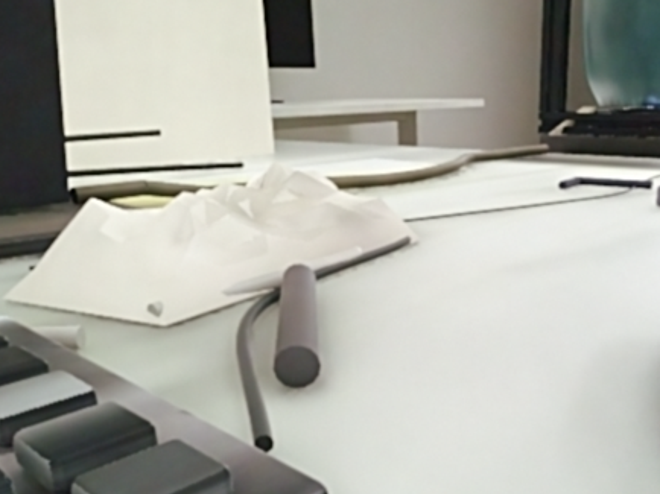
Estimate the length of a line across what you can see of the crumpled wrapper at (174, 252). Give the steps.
Actual span ≈ 12.9 cm
Endpoints: (16, 285), (389, 208)
Span in pixels = √((389 - 16)² + (285 - 208)²) = 381 px
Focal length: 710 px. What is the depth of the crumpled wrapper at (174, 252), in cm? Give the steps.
Depth = focal length · actual span / span in pixels = 710 · 12.9 / 381 = 24.0 cm
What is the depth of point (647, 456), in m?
0.122
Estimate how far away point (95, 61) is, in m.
0.529
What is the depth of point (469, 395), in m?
0.147
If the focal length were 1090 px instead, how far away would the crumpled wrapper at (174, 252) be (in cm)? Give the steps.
Depth = focal length · actual span / span in pixels = 1090 · 12.9 / 381 = 36.9 cm
